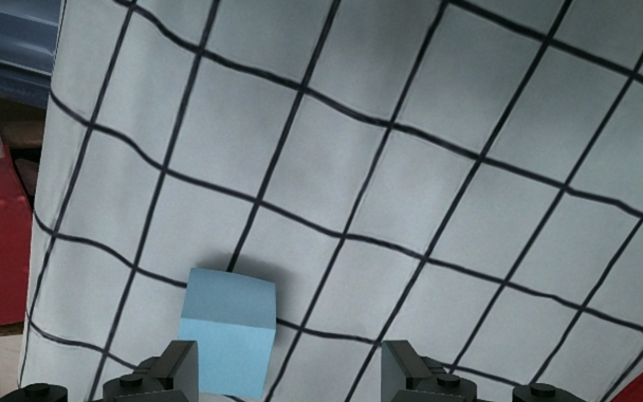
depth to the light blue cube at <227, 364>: 252 mm
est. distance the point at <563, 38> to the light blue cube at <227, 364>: 170 mm
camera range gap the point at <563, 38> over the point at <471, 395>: 100 mm
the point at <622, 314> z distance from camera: 298 mm
